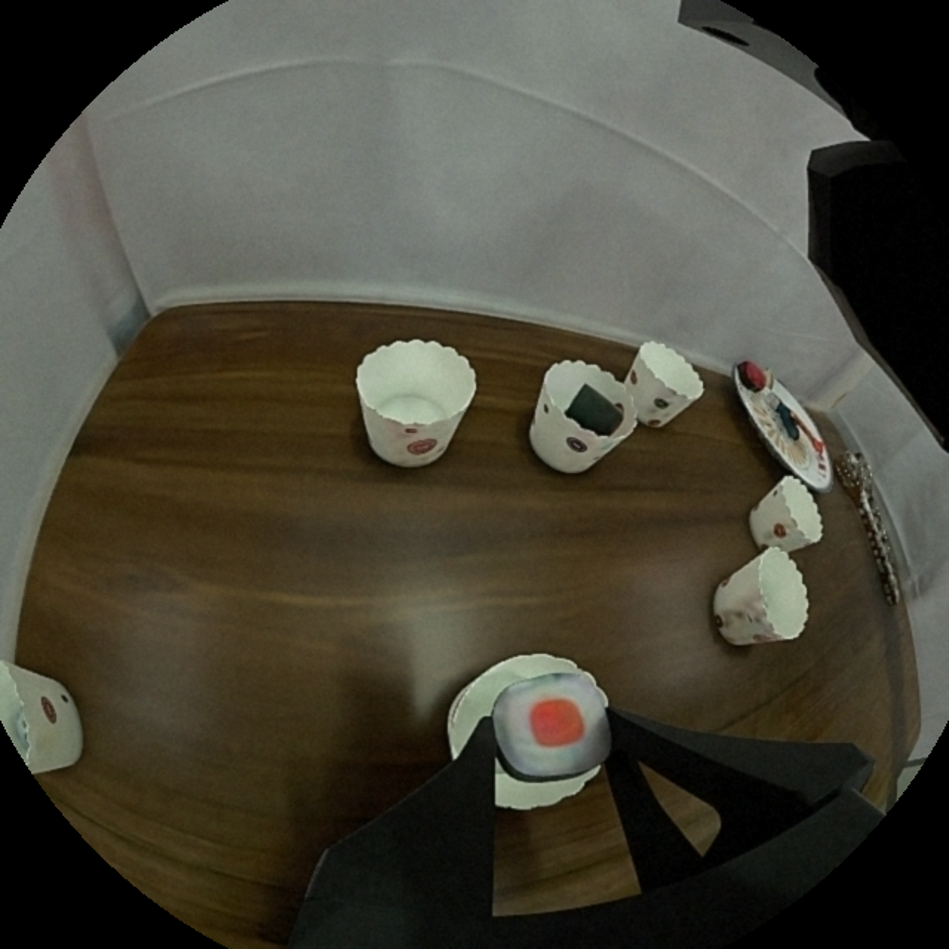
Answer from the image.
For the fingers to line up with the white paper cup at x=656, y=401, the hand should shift 11.3 cm right.
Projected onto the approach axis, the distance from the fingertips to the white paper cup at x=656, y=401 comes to 15.7 cm.
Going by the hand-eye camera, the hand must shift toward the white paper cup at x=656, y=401 up.
